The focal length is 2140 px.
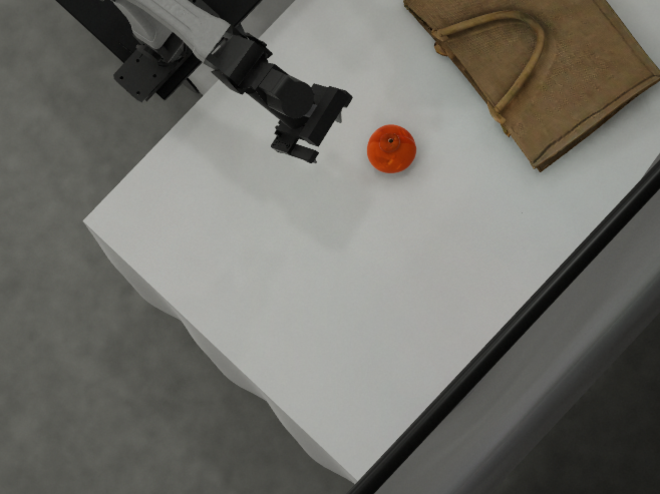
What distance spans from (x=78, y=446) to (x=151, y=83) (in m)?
1.04

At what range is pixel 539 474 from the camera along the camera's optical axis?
167.99 inches

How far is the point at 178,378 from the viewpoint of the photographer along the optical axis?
4.37 m

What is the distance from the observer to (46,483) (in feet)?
14.30

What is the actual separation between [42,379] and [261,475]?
497mm

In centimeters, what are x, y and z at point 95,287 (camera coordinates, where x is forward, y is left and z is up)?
(442.6, 48.4, -8.3)

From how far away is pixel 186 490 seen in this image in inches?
170.44

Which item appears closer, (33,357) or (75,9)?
(75,9)

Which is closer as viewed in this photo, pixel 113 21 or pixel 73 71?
pixel 113 21

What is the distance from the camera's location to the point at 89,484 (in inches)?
171.28

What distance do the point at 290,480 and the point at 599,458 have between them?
2.039ft

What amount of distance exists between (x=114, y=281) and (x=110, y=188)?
0.643ft

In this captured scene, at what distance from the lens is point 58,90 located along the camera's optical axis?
177.70 inches

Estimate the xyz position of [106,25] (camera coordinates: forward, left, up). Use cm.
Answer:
(367.0, 38.3, 38.0)

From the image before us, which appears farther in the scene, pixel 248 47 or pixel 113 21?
pixel 113 21

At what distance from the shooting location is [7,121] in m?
4.51

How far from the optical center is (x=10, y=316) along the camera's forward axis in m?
4.43

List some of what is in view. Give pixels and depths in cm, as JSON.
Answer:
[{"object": "brown bag", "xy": [572, 84], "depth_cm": 359.5}, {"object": "orange fruit", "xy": [395, 156], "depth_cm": 359.2}]
